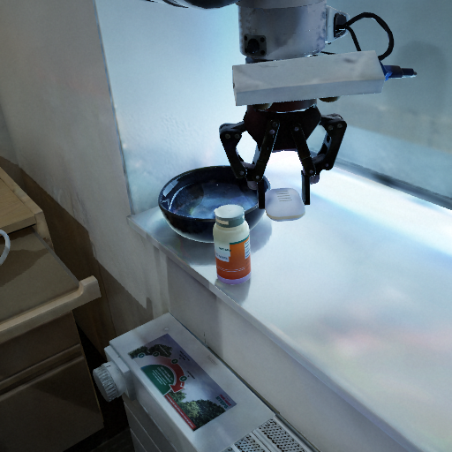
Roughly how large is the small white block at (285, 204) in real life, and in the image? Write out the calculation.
Real size ≈ 4.6 cm
Edges: (264, 204), (304, 204)
Apparent size = 304 − 264 = 40 px
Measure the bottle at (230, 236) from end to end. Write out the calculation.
Real size ≈ 11.1 cm
Edges: (228, 204), (235, 284)
Apparent size = √((235 − 228)² + (284 − 204)²) = 80 px
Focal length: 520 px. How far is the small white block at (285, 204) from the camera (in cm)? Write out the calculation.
Distance = focal length × real size / apparent size = 520 × 4.6 / 40 = 59.8 cm
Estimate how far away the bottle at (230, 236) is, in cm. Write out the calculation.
Distance = focal length × real size / apparent size = 520 × 11.1 / 80 = 72.2 cm
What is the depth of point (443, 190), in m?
0.789
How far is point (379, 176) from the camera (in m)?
0.878
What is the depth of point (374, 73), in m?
0.455
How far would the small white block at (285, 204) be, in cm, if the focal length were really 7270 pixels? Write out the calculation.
Distance = focal length × real size / apparent size = 7270 × 4.6 / 40 = 836.0 cm
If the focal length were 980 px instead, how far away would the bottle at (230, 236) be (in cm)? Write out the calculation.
Distance = focal length × real size / apparent size = 980 × 11.1 / 80 = 136.0 cm
